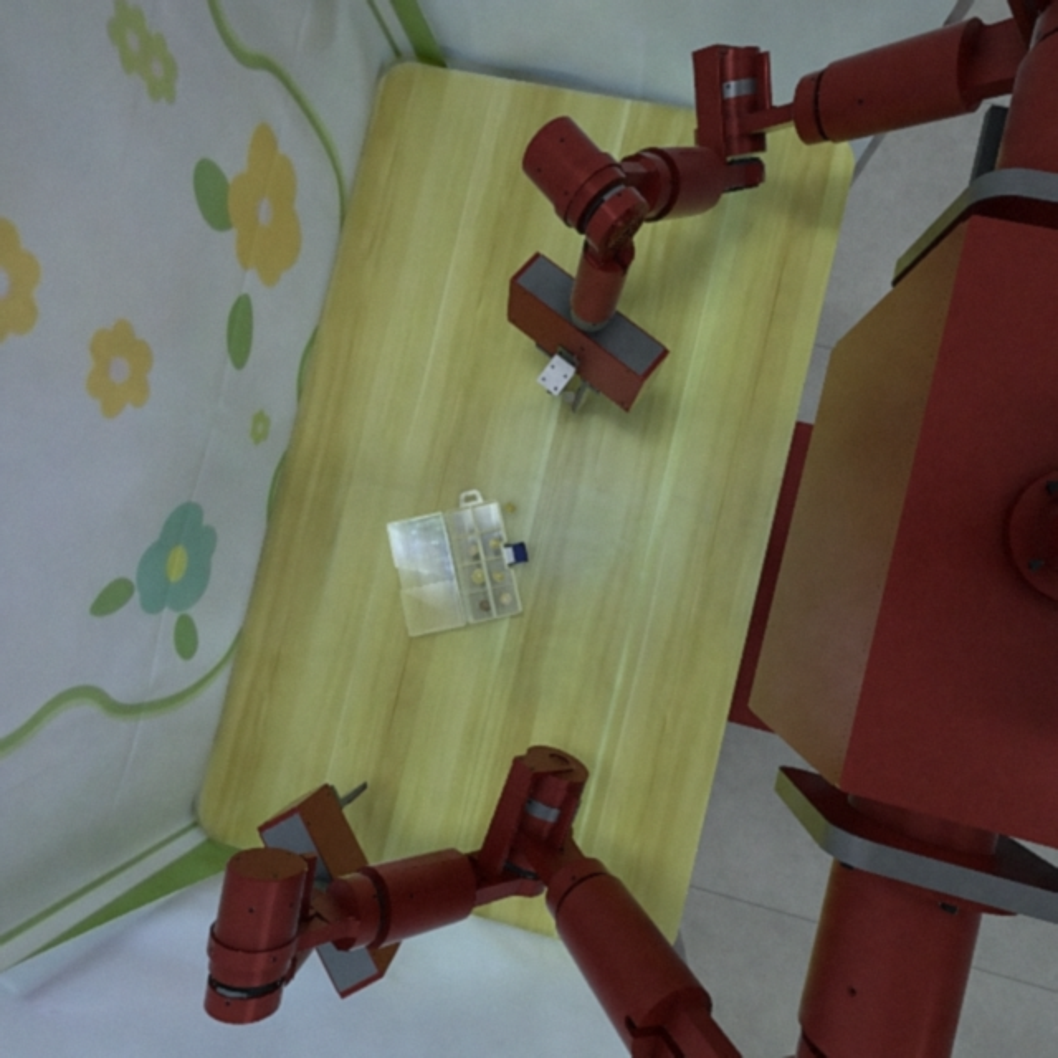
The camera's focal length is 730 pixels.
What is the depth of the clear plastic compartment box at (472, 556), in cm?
87.0
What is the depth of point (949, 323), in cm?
37.4
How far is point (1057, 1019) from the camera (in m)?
1.48
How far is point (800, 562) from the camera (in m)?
0.54
